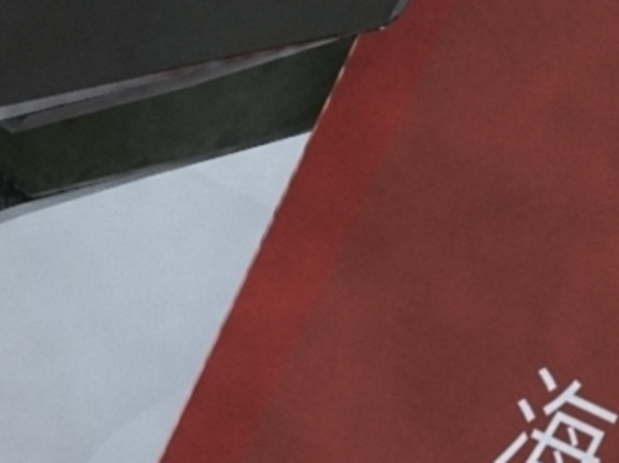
Taking pixel (271, 277) as the closer one, how much farther is pixel (175, 313)? Answer in meters.
0.252 m
What depth does the camera see pixel (60, 406) at? Answer in meters.
0.780 m
Pixel (0, 254) vs pixel (224, 51): is the first one farther from the camera? Reply YES or NO.
YES
How far is pixel (180, 81) from me, looking through this camera? Answer in meters.
0.467 m
Report the depth value at pixel (371, 453). Answer in meters.
0.530 m
